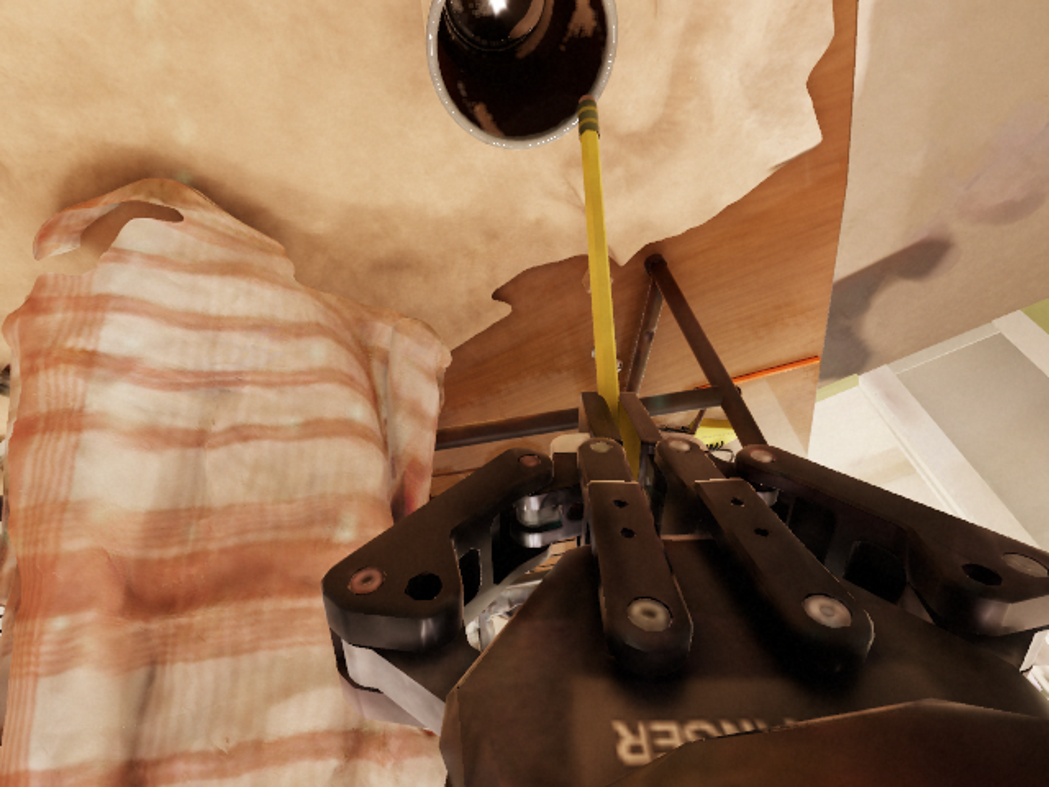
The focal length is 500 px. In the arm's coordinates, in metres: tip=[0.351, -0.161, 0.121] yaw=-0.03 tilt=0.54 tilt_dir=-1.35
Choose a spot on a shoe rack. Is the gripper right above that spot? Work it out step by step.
Shoe rack: at (676, 400)
Going straight down, the gripper lands at: (507, 127)
Offset right in the picture: about 0.084 m
Offset up in the picture: about -0.110 m
Picture right, in the arm's axes = (cos(yaw), sin(yaw)) = (cos(-0.03), sin(-0.03)) = (1.000, -0.030)
Picture up, in the arm's axes = (-sin(yaw), cos(yaw)) = (0.030, 1.000)
Move = offset right * picture right + offset up * picture up = 0.084 * (1.000, -0.030) + (-0.110) * (0.030, 1.000) = (0.081, -0.113) m
Target = tip + move = (0.351, -0.161) + (0.081, -0.113) = (0.432, -0.274) m
Distance to move = sqrt(0.081^2 + (-0.113)^2) = 0.139 m
Lined up (within 0.02 m)? 0.139 >= 0.02, so no
